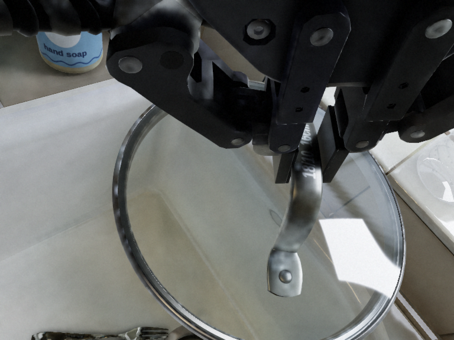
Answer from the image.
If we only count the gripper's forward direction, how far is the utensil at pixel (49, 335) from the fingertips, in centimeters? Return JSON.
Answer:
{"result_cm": 32.2}
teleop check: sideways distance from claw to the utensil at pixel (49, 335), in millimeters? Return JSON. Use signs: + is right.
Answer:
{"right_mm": -289}
